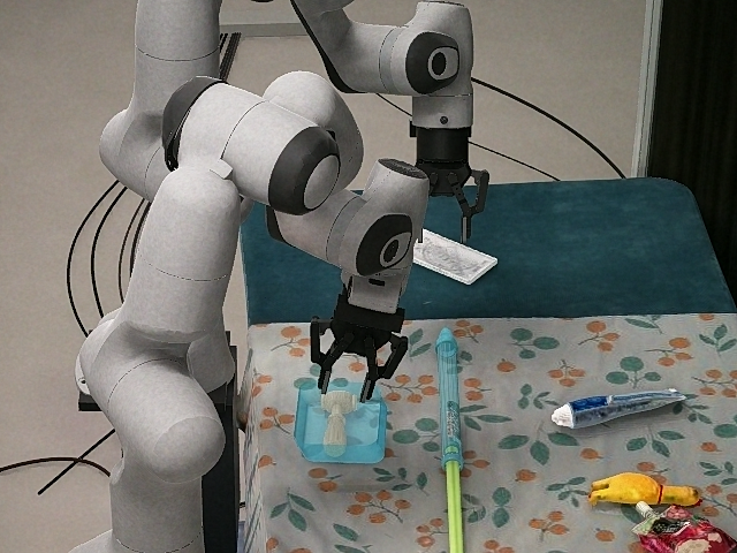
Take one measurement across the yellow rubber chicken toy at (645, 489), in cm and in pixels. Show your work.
Actual size ≈ 13.6 cm
Opposite edges: (591, 489), (694, 489)
Apparent size = 694 - 591 = 103 px
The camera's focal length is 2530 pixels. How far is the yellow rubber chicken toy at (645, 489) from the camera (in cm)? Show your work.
Depth = focal length × actual size / apparent size = 2530 × 13.6 / 103 = 334.1 cm
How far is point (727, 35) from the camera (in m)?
3.940
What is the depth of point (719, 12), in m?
3.915
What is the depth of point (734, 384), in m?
3.565
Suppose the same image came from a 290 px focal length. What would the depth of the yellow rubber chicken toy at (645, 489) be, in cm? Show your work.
Depth = focal length × actual size / apparent size = 290 × 13.6 / 103 = 38.3 cm
